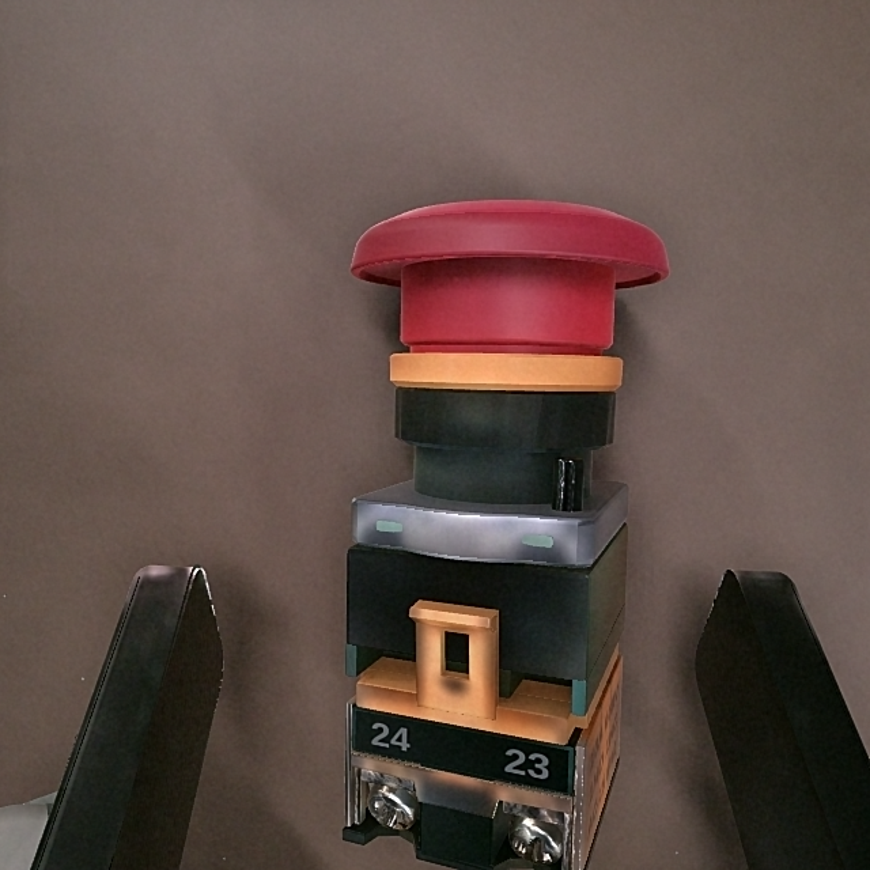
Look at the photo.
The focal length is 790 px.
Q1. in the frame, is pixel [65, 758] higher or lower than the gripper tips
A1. lower

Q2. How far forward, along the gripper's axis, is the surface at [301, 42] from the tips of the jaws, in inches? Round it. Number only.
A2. 2

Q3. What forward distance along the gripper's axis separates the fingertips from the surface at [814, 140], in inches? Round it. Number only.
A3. 2

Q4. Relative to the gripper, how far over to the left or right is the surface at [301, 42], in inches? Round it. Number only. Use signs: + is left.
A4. 1

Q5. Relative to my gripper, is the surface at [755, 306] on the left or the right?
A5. right

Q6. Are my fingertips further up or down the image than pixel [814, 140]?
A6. down

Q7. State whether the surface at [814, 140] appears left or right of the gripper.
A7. right

